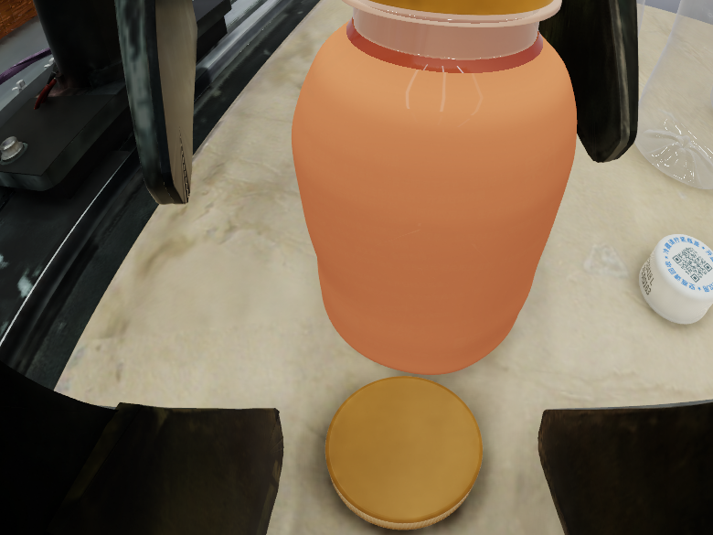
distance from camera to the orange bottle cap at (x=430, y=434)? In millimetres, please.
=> 111 millimetres
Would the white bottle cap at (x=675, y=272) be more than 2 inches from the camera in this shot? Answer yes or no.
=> yes
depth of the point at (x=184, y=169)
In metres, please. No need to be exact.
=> 0.09 metres
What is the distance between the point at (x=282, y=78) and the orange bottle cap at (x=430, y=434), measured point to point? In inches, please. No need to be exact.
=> 8 inches
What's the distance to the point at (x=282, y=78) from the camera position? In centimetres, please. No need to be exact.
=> 25 centimetres
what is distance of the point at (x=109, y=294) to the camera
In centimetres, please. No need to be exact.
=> 16 centimetres
